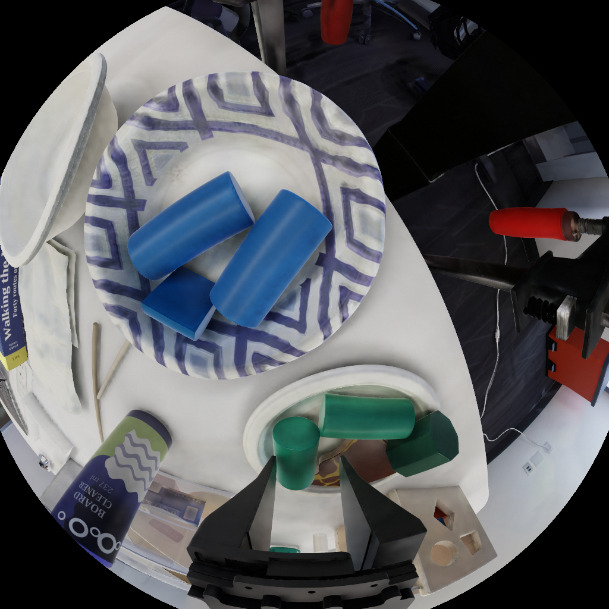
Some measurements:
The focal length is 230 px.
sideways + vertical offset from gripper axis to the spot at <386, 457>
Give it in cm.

6.3 centimetres to the right, then 1.4 centimetres down

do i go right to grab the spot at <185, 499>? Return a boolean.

false

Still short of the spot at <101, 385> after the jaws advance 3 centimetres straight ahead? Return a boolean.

false

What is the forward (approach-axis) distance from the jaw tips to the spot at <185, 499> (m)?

0.036 metres

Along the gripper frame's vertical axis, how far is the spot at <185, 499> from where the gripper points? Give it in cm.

9.2 centimetres down

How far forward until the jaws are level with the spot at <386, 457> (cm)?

2.2 centimetres

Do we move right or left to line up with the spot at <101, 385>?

left

